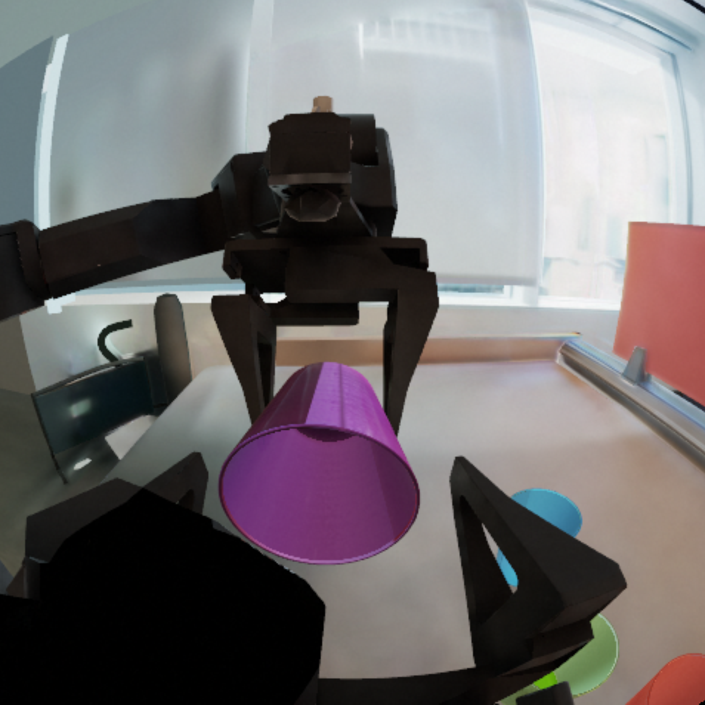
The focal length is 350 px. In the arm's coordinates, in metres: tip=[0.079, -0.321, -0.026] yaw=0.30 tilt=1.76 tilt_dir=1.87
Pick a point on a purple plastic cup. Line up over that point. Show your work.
Purple plastic cup: pixel (287, 466)
Going straight down, the gripper lands at: (329, 544)
Error right in the image ≈ -0.023 m
Error up in the image ≈ 0.041 m
Image right, in the arm's axes = (cos(yaw), sin(yaw)) = (cos(0.30), sin(0.30)) = (0.955, 0.296)
Image up, in the arm's axes = (-sin(yaw), cos(yaw)) = (-0.296, 0.955)
Move = error right · image right + error up · image up = -0.023 · (0.955, 0.296) + 0.041 · (-0.296, 0.955) = (-0.034, 0.032) m
Goal = tip + move = (0.079, -0.321) + (-0.034, 0.032) = (0.045, -0.289) m
Distance to move = √((-0.034)² + 0.032²) = 0.047 m
Already lined up (within 0.02 m)? 0.047 ≥ 0.02, so no
